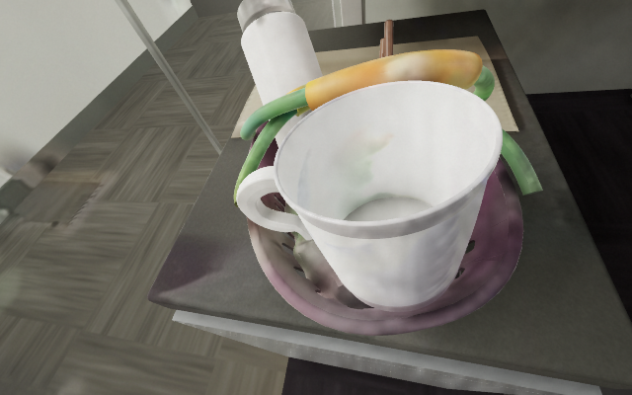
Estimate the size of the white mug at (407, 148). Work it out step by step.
Real size ≈ 7.7 cm
Edges: (326, 259), (454, 85)
Size in pixels = √((454 - 326)² + (259 - 85)²) = 216 px
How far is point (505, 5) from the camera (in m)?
0.870
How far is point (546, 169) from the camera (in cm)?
25.2
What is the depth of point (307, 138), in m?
0.114
